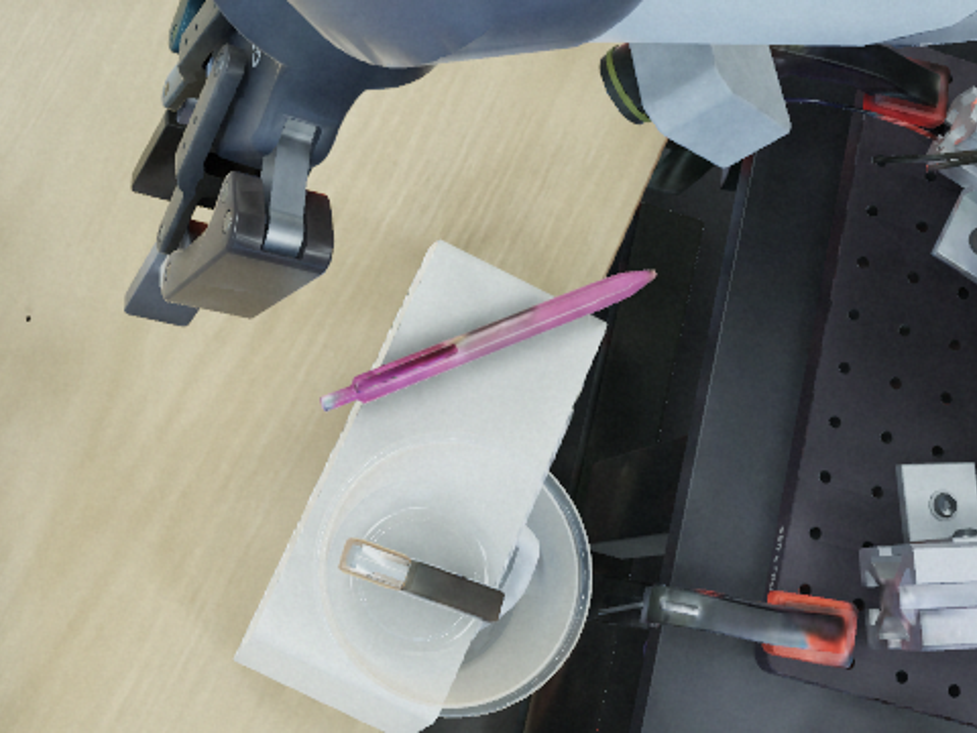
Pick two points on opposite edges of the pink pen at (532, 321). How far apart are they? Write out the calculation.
Real size: about 14.2 cm
Endpoints: (321, 405), (655, 273)
Size in pixels = sqrt((655 - 321)^2 + (405 - 273)^2) = 359 px
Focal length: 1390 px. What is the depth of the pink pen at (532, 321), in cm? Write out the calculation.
Depth = focal length * real size / size in pixels = 1390 * 14.2 / 359 = 55.0 cm
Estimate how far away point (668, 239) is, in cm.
136.9
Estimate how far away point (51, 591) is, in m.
0.548
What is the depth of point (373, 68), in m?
0.335
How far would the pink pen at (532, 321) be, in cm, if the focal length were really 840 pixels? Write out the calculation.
Depth = focal length * real size / size in pixels = 840 * 14.2 / 359 = 33.2 cm
